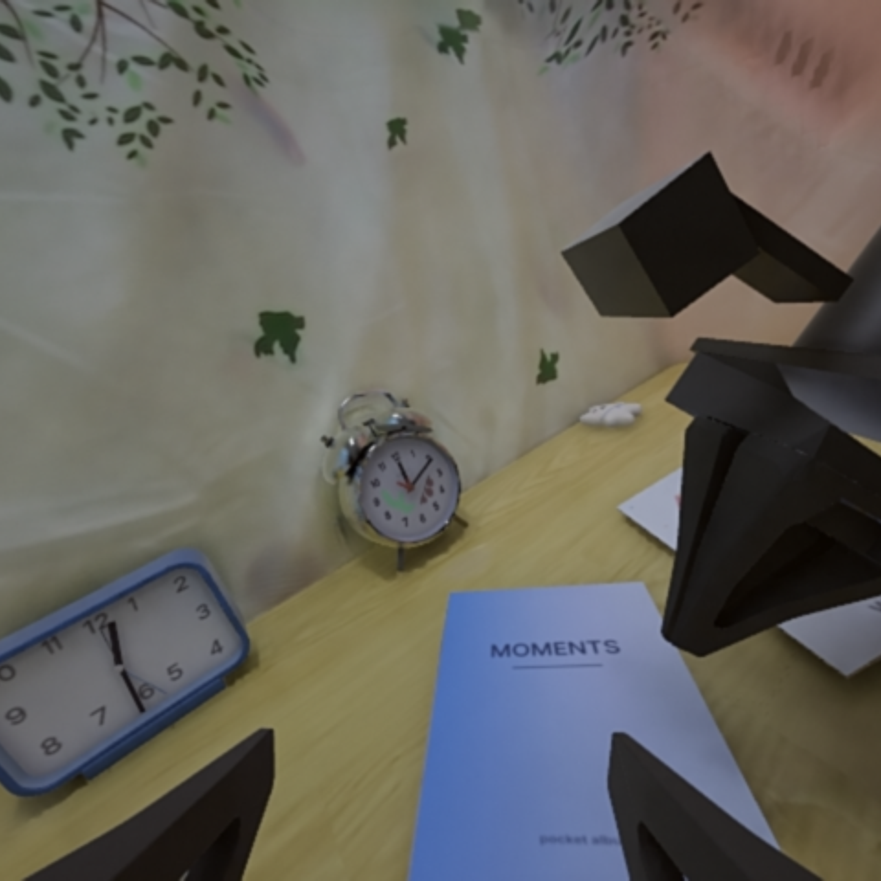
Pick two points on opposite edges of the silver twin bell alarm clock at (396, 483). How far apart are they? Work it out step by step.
Physical size ≈ 15.2 cm
Endpoints: (349, 396), (428, 541)
Apparent size = √((428 − 349)² + (541 − 396)²) = 165 px
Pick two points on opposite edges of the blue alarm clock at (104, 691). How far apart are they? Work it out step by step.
Physical size ≈ 10.7 cm
Endpoints: (61, 609), (135, 749)
Apparent size = √((135 − 61)² + (749 − 609)²) = 158 px
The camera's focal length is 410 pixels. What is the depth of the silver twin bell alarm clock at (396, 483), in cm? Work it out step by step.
Depth = focal length × physical size / apparent size = 410 × 15.2 / 165 = 37.8 cm
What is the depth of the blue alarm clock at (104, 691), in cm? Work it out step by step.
Depth = focal length × physical size / apparent size = 410 × 10.7 / 158 = 27.8 cm
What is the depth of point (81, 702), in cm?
27.3
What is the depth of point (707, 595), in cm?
13.4
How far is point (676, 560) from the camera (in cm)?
14.3
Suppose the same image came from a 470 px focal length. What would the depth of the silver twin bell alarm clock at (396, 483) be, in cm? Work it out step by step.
Depth = focal length × physical size / apparent size = 470 × 15.2 / 165 = 43.3 cm
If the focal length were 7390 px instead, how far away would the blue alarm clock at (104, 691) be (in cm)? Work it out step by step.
Depth = focal length × physical size / apparent size = 7390 × 10.7 / 158 = 500.5 cm
